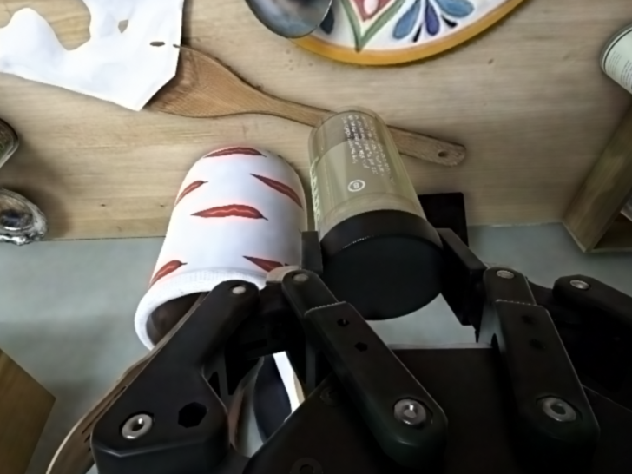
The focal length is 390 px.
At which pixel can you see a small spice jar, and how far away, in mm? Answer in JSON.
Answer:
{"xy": [629, 54], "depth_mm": 314}

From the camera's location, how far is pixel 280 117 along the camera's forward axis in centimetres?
36.2

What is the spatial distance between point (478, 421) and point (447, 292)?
0.254 ft

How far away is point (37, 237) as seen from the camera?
0.44 m

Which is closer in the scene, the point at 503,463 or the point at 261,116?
the point at 503,463

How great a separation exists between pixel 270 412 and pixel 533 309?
28.3cm

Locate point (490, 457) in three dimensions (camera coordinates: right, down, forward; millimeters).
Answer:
(29, 37, 71)

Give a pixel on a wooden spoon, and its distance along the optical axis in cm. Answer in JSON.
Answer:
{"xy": [196, 95], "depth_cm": 34.2}

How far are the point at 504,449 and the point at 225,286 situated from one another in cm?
7.7

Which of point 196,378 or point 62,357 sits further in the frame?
point 62,357

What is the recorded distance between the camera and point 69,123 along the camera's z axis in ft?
1.19

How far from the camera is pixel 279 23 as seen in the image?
0.842 feet

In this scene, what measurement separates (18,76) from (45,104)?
0.097 ft

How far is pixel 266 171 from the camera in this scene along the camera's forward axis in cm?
36.6

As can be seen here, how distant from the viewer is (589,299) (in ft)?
0.37

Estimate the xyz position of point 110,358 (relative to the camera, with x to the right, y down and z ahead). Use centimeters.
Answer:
(-20.2, 11.7, 38.5)

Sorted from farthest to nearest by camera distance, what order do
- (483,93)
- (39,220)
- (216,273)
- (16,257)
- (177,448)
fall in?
(16,257) → (39,220) → (483,93) → (216,273) → (177,448)

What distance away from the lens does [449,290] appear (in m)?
0.15

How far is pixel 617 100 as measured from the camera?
0.38 metres
